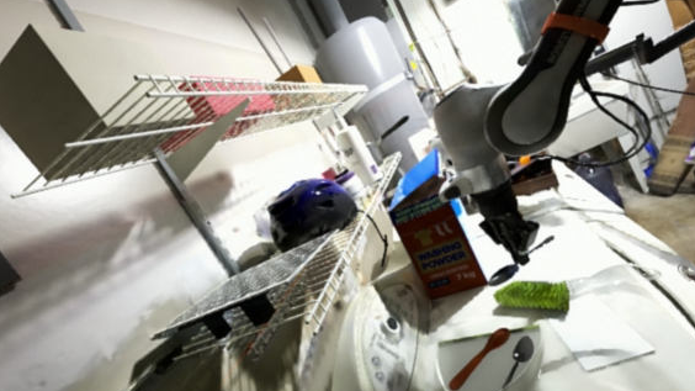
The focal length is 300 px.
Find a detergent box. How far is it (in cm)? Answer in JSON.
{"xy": [447, 231], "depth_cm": 73.2}
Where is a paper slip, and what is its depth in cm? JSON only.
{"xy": [616, 338], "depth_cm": 48.3}
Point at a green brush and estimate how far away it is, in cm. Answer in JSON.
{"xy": [550, 290], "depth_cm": 60.1}
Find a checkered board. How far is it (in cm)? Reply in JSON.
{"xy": [249, 305], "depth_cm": 44.2}
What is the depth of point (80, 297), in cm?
45.8
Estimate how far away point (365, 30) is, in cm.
169.4
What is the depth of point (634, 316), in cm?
50.4
